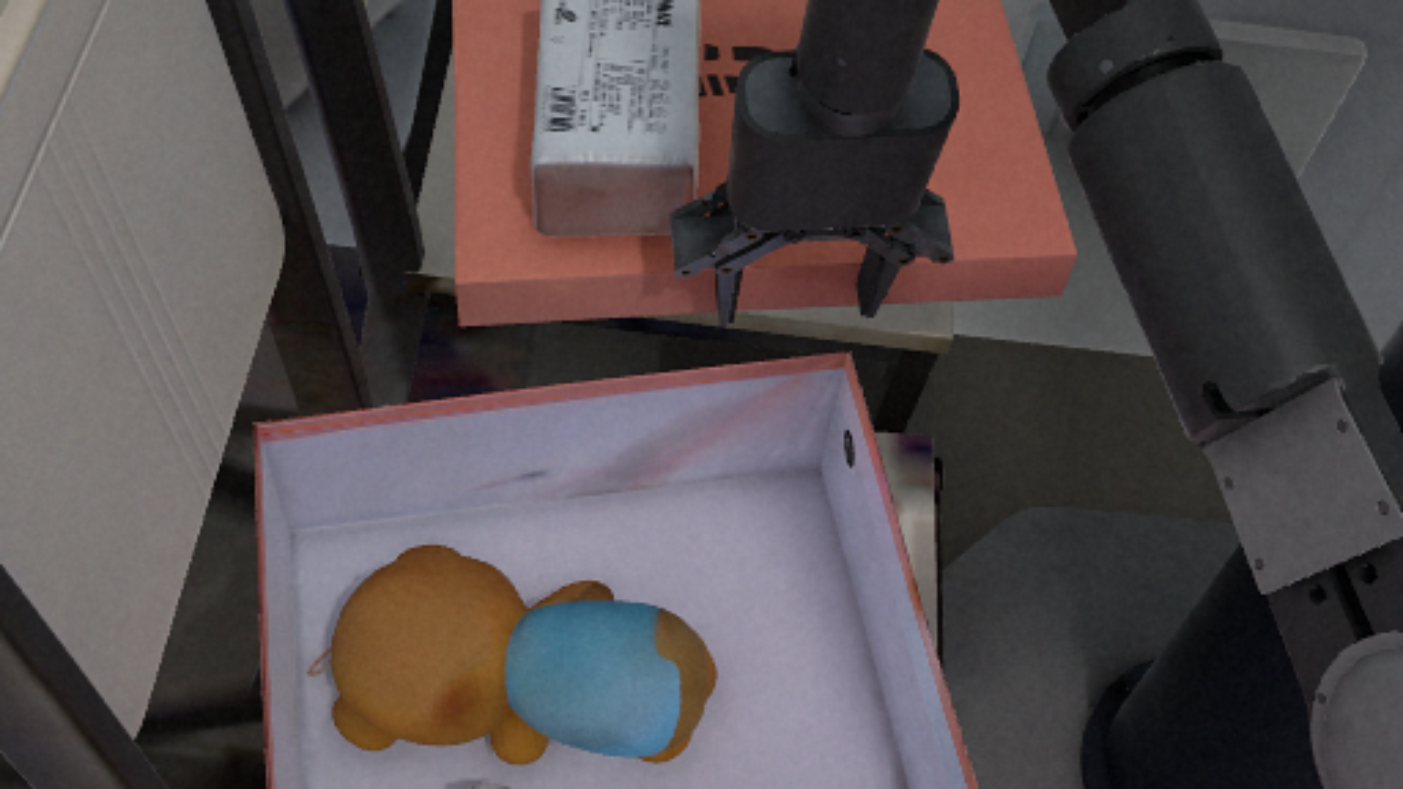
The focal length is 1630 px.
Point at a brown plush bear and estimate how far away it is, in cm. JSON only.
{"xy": [637, 675], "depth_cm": 81.4}
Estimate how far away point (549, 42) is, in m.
0.854
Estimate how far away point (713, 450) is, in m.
0.948
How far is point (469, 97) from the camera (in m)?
0.901
